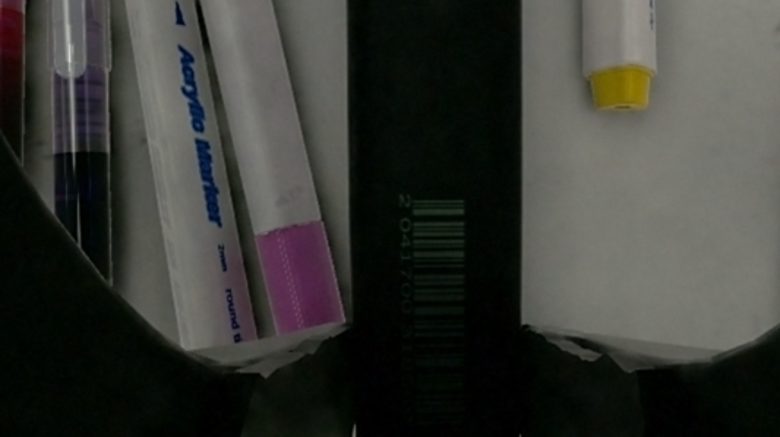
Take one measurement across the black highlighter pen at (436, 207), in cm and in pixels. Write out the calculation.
Physical span ~ 2.6 cm
Edge pixels: (348, 208), (523, 207)
Span in pixels = sqrt((523 - 348)**2 + (208 - 207)**2) = 175 px
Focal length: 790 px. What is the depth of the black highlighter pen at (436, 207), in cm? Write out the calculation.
Depth = focal length * physical span / span in pixels = 790 * 2.6 / 175 = 11.7 cm
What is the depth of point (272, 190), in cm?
14.5
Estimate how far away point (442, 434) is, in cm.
11.1
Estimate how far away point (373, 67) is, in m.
0.116
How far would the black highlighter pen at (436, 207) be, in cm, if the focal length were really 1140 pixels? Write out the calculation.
Depth = focal length * physical span / span in pixels = 1140 * 2.6 / 175 = 16.9 cm
